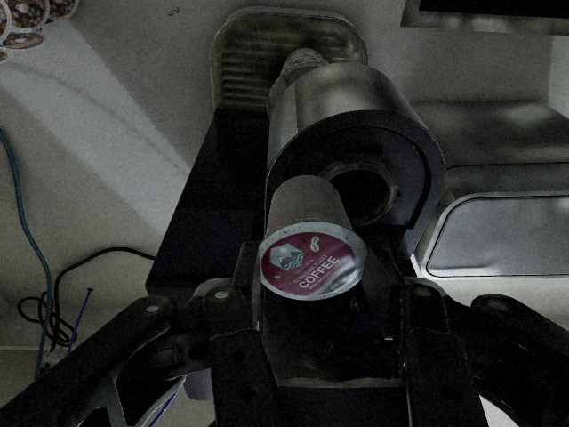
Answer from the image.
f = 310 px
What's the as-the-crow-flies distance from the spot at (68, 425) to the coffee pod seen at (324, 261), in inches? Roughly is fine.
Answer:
4 inches
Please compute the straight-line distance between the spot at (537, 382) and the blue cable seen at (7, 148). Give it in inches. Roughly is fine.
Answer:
27 inches
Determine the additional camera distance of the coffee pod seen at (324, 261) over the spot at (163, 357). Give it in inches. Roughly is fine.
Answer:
2 inches
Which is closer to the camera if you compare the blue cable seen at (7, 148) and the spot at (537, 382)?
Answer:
The spot at (537, 382)
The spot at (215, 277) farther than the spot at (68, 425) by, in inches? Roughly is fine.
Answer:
7 inches
